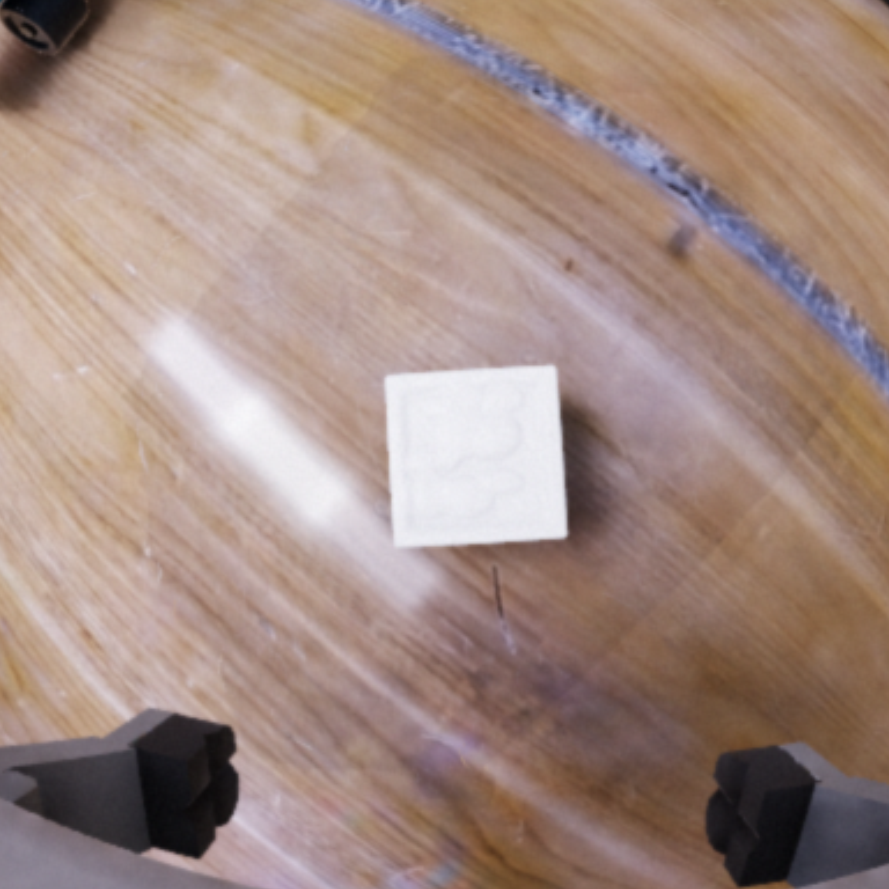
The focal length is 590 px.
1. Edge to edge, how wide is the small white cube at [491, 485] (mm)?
53 mm.
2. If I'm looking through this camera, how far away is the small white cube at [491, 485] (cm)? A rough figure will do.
18 cm.
